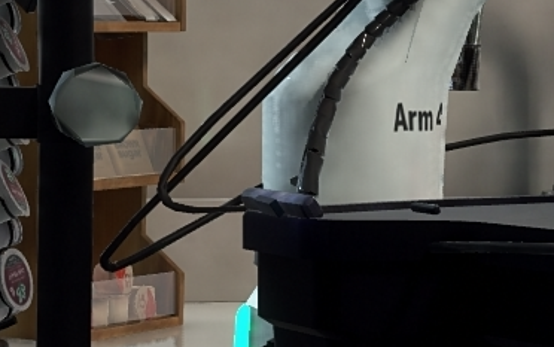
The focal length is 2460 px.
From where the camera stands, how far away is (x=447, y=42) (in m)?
1.474

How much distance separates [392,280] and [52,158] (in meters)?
0.178

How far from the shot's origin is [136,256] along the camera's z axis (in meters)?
1.442

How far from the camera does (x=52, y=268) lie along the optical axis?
45.97 inches

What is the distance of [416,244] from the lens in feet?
3.944

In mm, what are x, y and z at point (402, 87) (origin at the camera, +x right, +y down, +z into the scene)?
(74, -51, 1458)

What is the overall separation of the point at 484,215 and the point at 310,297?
132 mm

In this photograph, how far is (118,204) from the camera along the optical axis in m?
2.263

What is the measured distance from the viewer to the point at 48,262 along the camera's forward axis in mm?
1169

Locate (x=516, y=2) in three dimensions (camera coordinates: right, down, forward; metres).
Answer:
(0.241, -0.172, 2.493)

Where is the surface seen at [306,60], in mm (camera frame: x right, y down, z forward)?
(17, -68, 1477)

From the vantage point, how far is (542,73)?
250.3 centimetres

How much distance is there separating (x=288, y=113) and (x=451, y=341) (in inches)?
11.55

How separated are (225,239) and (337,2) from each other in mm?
1003

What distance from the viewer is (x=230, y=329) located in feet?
7.264

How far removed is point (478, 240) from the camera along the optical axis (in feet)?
3.904

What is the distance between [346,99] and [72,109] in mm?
348
